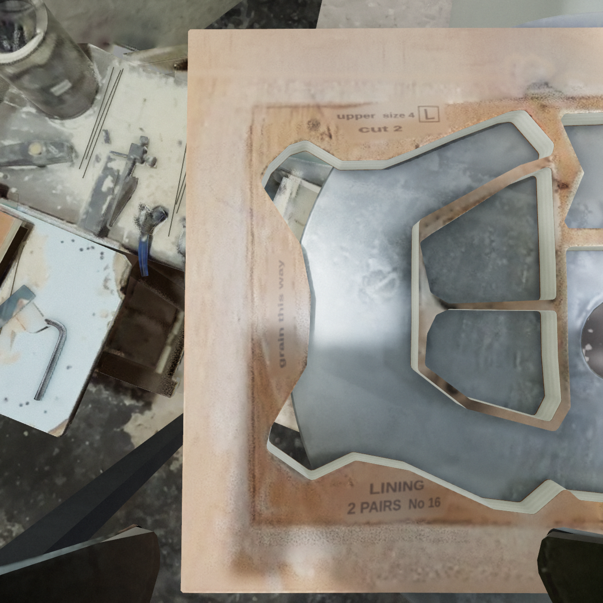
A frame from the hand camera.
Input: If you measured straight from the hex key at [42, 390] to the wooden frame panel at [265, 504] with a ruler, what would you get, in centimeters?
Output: Measured in 3D, the distance from the hex key at [42, 390] to the wooden frame panel at [265, 504] is 50.4 cm.
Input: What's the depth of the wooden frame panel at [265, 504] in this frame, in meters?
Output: The camera is separated from the wooden frame panel at [265, 504] by 0.186 m.
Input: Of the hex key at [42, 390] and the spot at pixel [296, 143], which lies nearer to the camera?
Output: Looking at the hex key at [42, 390] and the spot at pixel [296, 143], what sits nearer the lens is the spot at pixel [296, 143].
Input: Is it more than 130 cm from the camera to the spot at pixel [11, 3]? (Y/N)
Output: N
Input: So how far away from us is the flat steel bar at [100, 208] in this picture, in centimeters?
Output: In camera coordinates, the flat steel bar at [100, 208] has a depth of 62.9 cm.
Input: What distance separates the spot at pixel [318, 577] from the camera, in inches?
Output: In this image, the depth of the spot at pixel [318, 577] is roughly 7.3 in.
